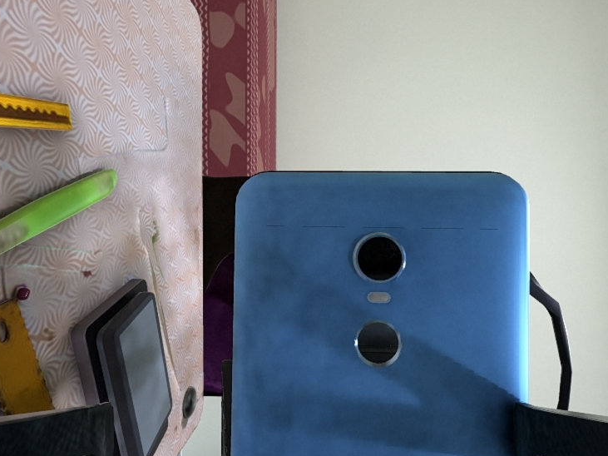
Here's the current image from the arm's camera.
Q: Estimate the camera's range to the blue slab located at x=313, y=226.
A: 3.6 inches
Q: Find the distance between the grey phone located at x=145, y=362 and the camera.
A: 9.7 inches
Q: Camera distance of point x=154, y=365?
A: 10.2 inches
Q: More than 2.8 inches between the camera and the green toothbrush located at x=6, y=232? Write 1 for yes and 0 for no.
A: 1
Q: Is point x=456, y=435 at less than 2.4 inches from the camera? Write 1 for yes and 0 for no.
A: 0
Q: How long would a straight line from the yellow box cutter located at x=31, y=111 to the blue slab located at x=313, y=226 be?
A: 6.4 inches
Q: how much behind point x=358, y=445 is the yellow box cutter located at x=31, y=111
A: 3.3 inches
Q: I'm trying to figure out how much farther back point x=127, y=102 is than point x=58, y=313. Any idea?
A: 2.5 inches
